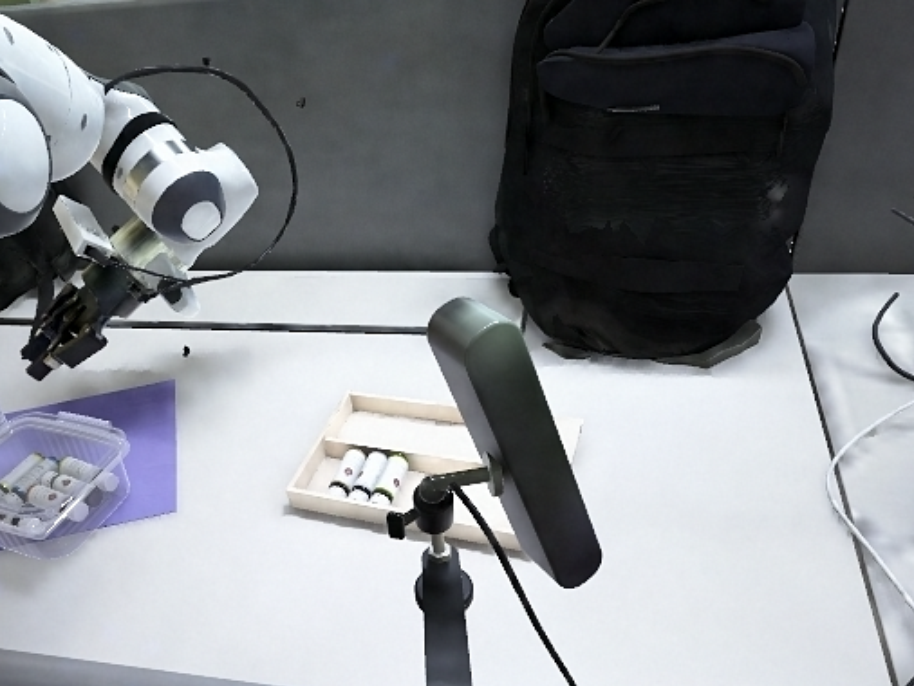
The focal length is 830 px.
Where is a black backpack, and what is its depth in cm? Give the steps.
Pixel: (640, 132)
Endpoints: (502, 166), (810, 186)
Size in the image = √((810 − 502)² + (186 − 166)²) = 309 px
Real size ≈ 35.8 cm
Distance from the camera = focal length × real size / size in the image = 830 × 35.8 / 309 = 96.2 cm
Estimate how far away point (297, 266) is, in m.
1.333
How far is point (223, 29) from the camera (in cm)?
111.7
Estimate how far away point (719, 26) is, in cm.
83.3
